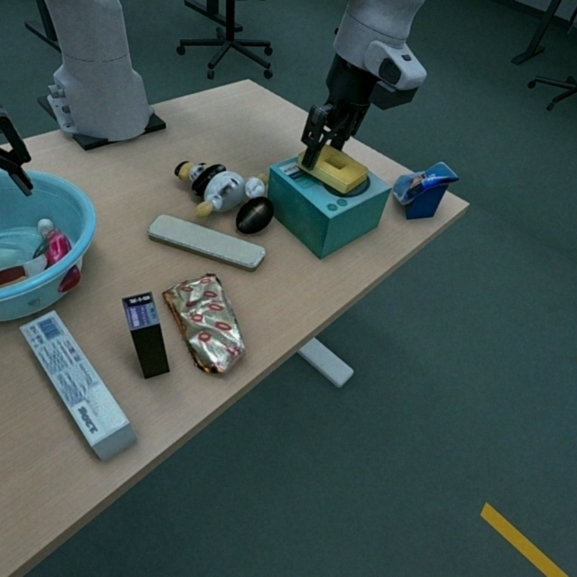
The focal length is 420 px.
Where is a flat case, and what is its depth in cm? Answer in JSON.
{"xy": [178, 237], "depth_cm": 65.0}
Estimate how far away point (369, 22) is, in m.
0.511
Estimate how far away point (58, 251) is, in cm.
55.5
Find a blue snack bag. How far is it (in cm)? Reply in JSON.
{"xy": [430, 189], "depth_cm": 75.7}
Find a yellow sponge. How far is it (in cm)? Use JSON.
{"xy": [342, 177], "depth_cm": 64.7}
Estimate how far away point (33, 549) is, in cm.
39.0
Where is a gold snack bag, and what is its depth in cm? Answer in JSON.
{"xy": [204, 317], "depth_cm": 55.2}
